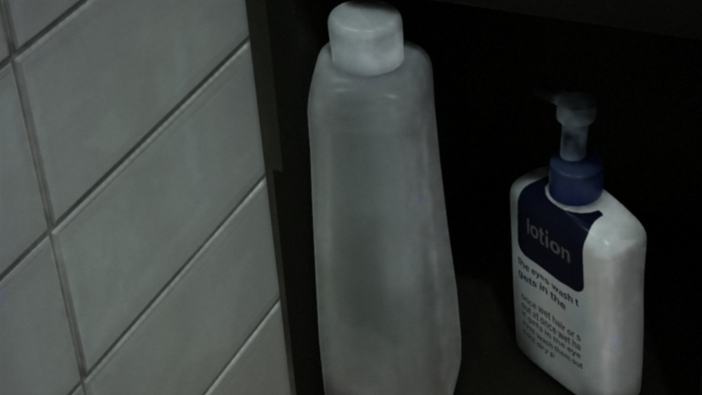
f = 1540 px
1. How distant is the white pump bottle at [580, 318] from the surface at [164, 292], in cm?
19.7 centimeters
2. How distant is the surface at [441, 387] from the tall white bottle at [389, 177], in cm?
12.3 centimeters
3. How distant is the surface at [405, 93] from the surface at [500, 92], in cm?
24.4 centimeters
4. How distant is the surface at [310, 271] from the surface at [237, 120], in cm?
9.3 centimeters
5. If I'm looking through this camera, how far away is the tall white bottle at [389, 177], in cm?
66.4 centimeters
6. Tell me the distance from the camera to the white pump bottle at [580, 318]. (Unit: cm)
72.3 centimeters
